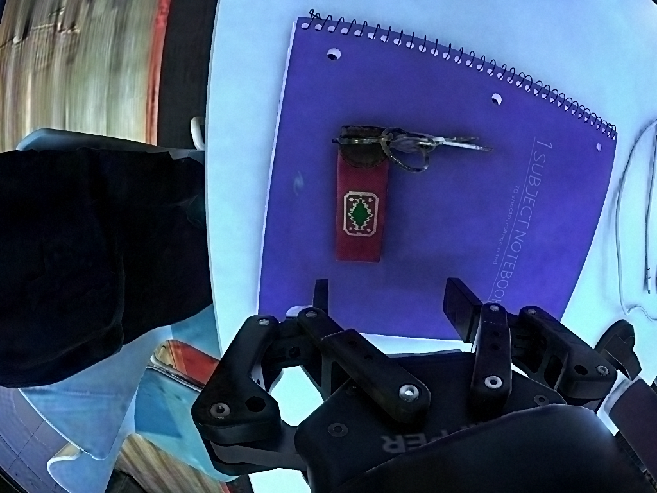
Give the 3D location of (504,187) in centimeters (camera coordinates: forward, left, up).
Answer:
(17.8, -12.1, 4.1)

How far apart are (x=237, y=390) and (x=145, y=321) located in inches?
14.83

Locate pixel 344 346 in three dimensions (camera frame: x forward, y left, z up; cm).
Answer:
(9.0, -0.5, -3.1)

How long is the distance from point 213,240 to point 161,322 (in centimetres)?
28.2

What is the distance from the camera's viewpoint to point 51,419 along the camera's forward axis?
229mm

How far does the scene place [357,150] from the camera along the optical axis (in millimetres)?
158

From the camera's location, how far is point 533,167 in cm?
17.2

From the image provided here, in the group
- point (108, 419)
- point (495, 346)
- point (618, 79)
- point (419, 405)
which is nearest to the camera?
point (419, 405)

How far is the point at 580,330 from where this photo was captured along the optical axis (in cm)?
23.3

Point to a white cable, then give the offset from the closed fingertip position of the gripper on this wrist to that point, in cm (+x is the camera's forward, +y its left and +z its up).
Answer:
(633,149), offset (-0.6, -25.4, 11.6)

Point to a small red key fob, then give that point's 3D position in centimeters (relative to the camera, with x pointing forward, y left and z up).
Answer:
[361, 162], at (16.0, -1.8, 4.6)

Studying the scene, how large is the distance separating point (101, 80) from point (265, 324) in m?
1.234

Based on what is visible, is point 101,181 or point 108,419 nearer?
point 101,181

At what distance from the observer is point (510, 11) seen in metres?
0.142

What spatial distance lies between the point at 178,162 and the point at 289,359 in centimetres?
28.5

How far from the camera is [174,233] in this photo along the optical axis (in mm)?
375

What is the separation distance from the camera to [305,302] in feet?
0.669

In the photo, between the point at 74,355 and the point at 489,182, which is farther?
the point at 74,355

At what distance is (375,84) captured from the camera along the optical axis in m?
0.158
